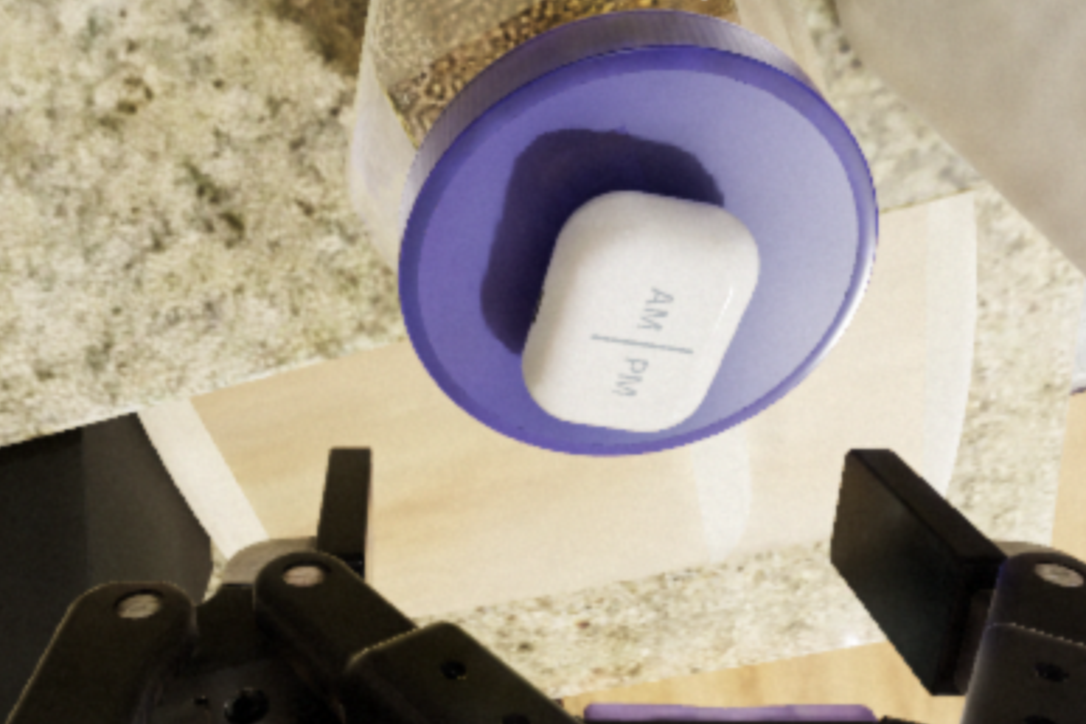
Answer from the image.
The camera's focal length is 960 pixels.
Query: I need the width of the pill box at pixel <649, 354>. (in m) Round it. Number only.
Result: 0.04
